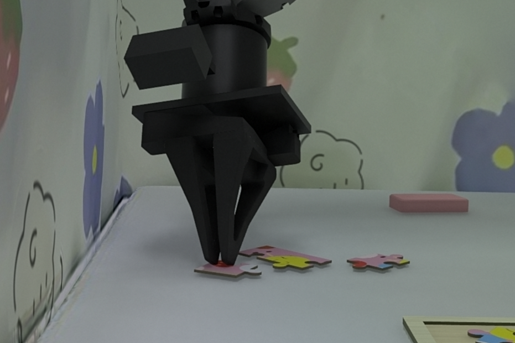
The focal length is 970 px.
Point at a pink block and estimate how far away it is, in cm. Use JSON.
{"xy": [405, 203], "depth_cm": 81.4}
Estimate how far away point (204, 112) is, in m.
0.61
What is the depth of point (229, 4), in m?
0.63
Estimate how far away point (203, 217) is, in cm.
59.7
